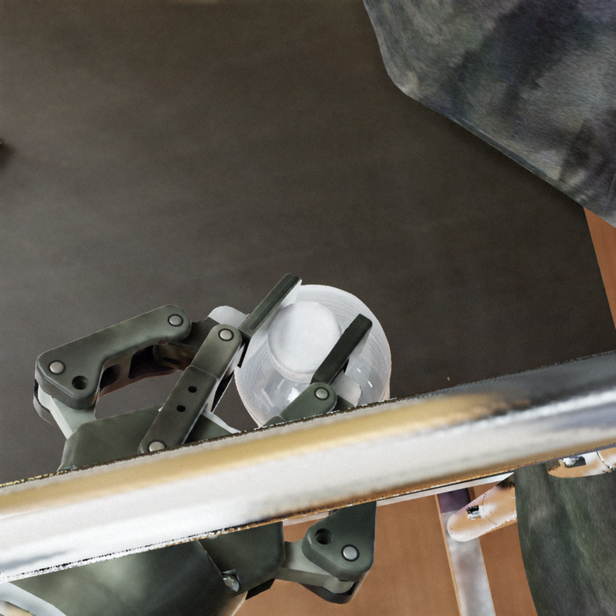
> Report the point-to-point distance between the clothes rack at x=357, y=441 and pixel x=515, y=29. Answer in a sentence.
The distance from the clothes rack at x=357, y=441 to pixel x=515, y=29 is 30 centimeters.
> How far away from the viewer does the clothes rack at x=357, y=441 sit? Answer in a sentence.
The range from the camera to the clothes rack at x=357, y=441 is 27 centimeters.
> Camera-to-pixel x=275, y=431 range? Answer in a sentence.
The z-distance from the camera to pixel x=275, y=431 is 27 centimeters.
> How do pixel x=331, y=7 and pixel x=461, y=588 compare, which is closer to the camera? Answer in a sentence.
Measured from the camera, the closer of pixel x=331, y=7 and pixel x=461, y=588 is pixel x=331, y=7.
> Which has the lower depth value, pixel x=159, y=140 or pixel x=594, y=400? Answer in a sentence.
Between pixel x=594, y=400 and pixel x=159, y=140, the nearer to the camera turns out to be pixel x=594, y=400.
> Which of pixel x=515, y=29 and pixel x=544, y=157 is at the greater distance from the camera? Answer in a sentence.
Of pixel x=515, y=29 and pixel x=544, y=157, the camera is farther from pixel x=544, y=157.
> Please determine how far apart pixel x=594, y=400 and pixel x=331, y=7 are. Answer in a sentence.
Pixel x=331, y=7 lies at a distance from pixel x=594, y=400 of about 52 centimeters.
